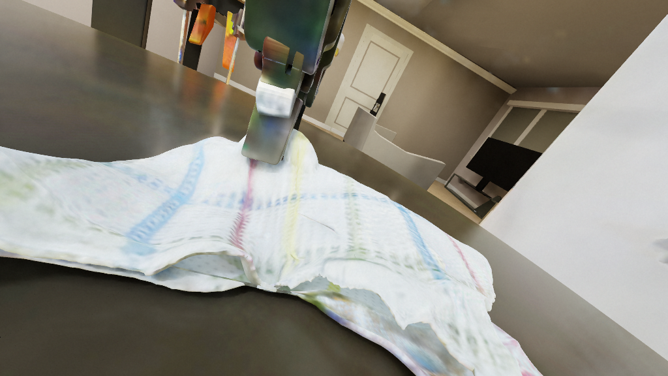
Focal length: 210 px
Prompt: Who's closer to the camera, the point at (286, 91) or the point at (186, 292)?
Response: point at (186, 292)

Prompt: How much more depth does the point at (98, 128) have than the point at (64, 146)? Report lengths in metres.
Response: 0.022

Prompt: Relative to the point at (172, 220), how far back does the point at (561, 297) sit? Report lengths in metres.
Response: 0.121

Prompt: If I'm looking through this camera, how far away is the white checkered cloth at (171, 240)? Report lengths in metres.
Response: 0.067

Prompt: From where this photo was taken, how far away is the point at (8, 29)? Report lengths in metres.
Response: 0.183

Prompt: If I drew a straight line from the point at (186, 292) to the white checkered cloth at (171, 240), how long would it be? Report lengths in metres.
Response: 0.018

